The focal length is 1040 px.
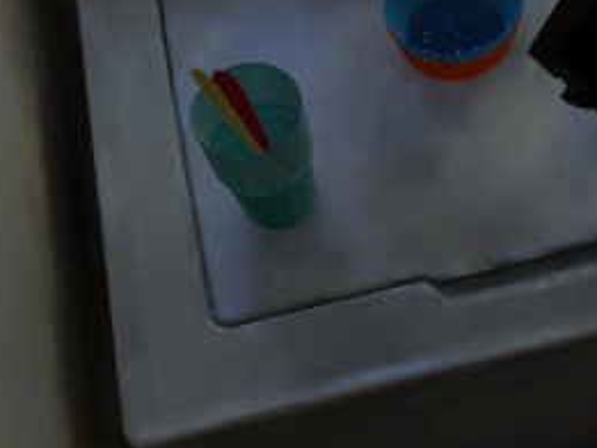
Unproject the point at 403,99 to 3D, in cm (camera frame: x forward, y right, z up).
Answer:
(92.6, 9.3, 11.1)

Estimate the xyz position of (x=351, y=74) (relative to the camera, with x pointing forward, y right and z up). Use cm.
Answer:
(94.9, 4.8, 13.7)

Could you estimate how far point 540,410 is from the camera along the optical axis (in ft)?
3.091

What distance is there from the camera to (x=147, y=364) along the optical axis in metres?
0.853

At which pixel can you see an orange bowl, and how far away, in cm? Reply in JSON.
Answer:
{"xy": [463, 74], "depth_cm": 90.4}

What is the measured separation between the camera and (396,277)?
84.7cm

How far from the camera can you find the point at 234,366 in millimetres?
838

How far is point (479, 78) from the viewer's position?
0.921 metres

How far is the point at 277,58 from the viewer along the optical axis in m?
0.972

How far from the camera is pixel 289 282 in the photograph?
2.830 feet

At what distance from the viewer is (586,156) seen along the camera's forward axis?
86.6 cm
